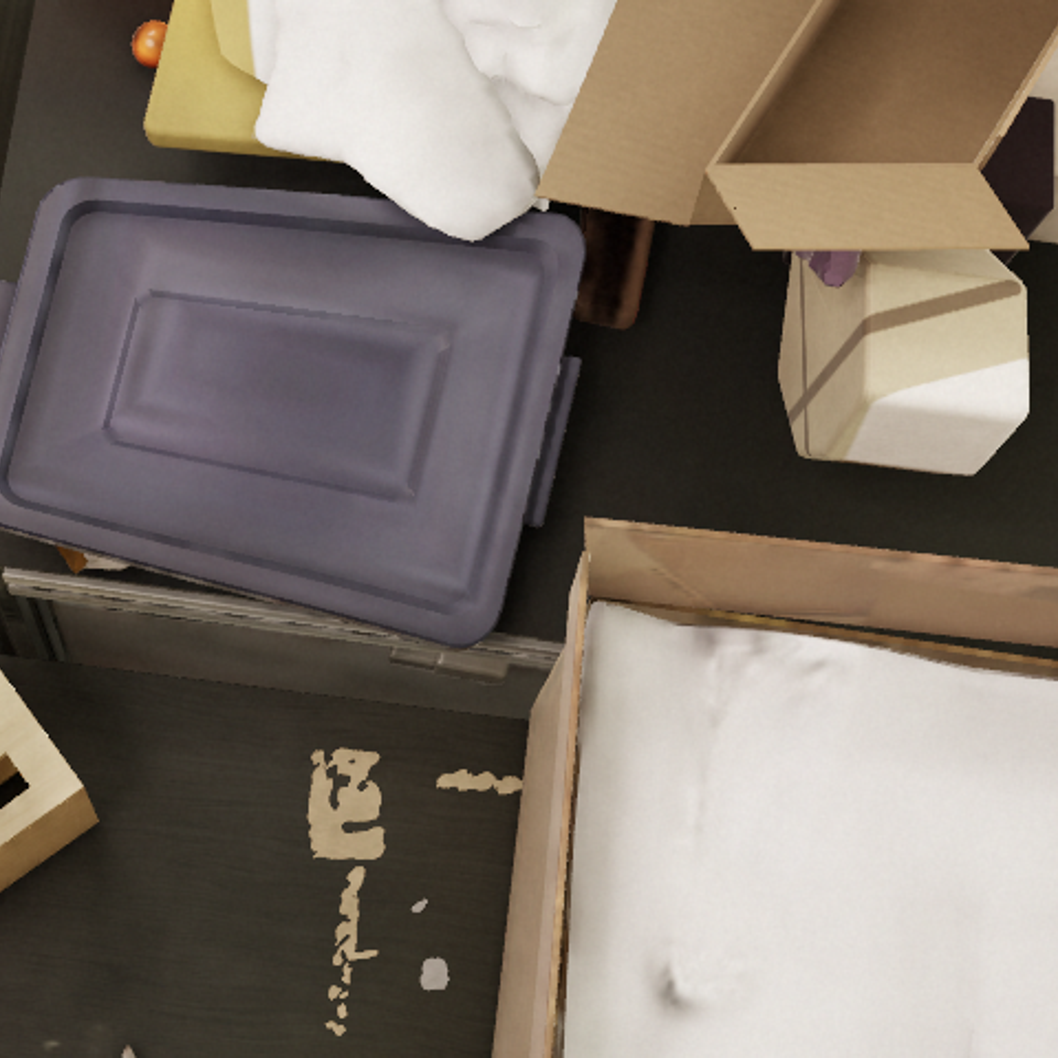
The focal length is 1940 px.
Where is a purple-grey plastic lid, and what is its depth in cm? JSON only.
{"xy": [307, 331], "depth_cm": 128.4}
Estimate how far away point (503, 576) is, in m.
1.284
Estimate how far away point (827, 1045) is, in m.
1.039
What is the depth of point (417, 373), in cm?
129.3
